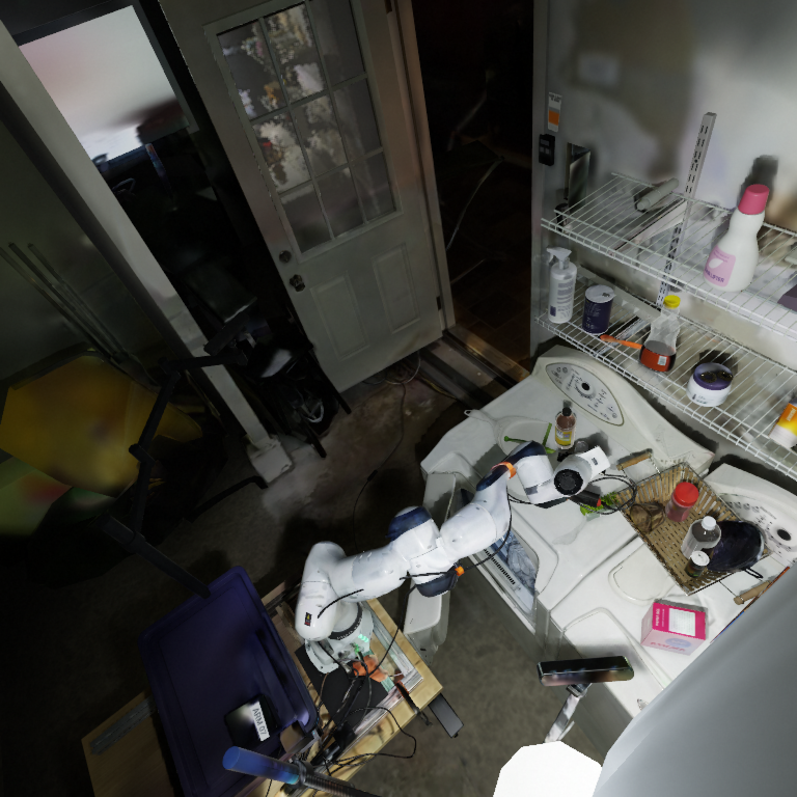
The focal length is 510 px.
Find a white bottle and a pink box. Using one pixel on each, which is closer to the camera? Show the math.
White bottle: pixel (733, 272), depth ≈ 110.6 cm
Pink box: pixel (665, 634), depth ≈ 123.1 cm
Depths: 110.6 < 123.1
Closer: white bottle
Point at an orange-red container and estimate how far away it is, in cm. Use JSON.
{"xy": [656, 351], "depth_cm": 145.4}
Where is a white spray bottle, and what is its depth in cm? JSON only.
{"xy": [556, 292], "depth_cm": 162.0}
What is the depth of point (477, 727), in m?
2.059
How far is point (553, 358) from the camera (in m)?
1.884
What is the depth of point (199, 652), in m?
1.490
